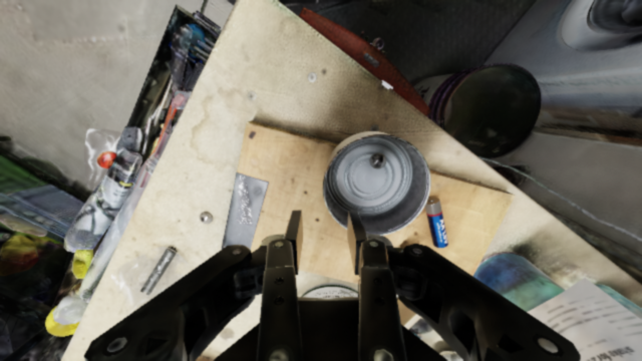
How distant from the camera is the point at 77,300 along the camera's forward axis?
467mm

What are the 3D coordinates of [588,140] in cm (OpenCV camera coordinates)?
(59.9, -8.9, 53.5)

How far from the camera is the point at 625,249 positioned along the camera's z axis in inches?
14.52

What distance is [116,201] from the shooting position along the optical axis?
403 millimetres

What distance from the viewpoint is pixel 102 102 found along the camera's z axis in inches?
43.64

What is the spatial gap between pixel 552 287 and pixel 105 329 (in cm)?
51.2

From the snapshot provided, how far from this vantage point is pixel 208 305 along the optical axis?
0.091m

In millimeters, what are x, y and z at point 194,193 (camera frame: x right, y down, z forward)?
(-134, 13, 253)

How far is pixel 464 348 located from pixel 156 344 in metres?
0.102

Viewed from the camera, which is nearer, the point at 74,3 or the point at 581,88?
the point at 581,88

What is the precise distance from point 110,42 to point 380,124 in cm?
136.4

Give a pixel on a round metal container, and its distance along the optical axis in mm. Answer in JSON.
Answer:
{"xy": [354, 181], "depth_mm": 221}

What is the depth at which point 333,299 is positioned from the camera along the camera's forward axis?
8.6cm

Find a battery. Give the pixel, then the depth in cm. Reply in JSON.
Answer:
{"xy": [433, 208], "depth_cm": 21.8}

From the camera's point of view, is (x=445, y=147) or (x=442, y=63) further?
(x=442, y=63)

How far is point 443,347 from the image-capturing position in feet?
0.987

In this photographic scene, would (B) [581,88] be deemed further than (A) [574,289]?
Yes

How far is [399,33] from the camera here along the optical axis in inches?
39.20

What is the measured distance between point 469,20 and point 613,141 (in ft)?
2.499
